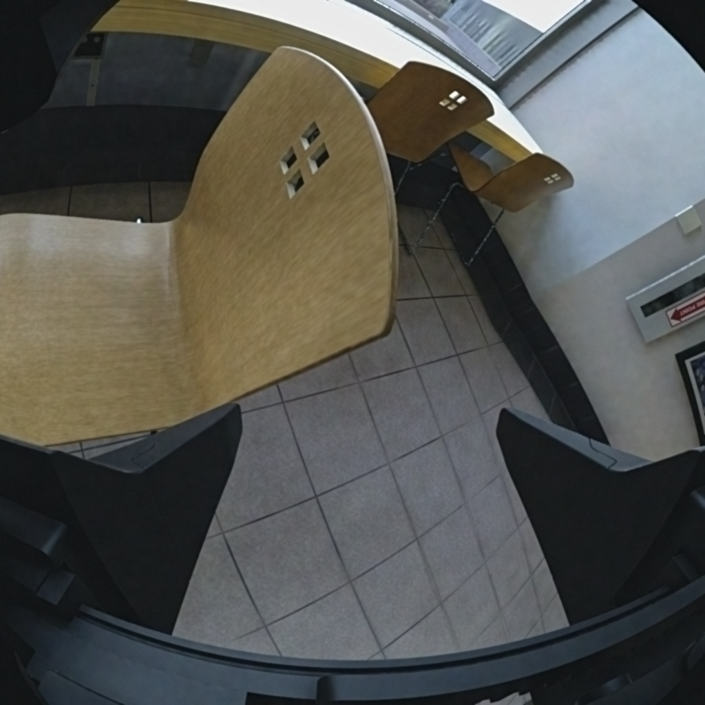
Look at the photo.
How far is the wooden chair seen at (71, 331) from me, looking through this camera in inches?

15.7

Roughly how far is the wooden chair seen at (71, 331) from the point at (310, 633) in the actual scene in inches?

38.3

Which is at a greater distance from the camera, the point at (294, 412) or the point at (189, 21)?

point at (294, 412)

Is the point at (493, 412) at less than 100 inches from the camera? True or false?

true

